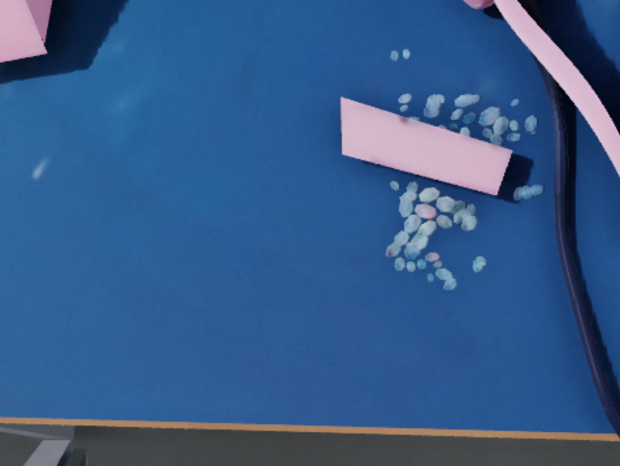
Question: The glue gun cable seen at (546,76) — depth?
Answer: 396 mm.

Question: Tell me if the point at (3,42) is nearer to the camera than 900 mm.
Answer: Yep.

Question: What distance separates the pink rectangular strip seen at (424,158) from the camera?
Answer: 403 mm.

